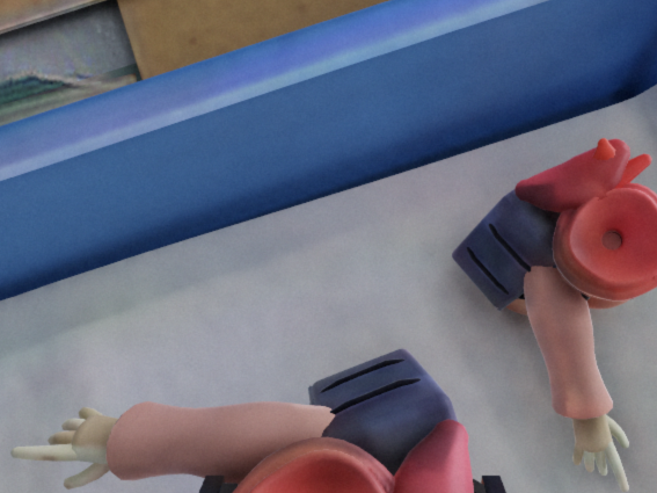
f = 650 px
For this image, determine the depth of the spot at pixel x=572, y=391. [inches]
8.0 in.
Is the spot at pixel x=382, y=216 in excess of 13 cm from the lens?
Yes.
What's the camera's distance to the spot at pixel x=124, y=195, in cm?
24.3 cm.
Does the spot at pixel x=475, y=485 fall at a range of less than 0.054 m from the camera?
No.
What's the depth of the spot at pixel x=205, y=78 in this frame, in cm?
21.7 cm.
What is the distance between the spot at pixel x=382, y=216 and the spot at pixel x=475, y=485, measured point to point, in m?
0.154 m.
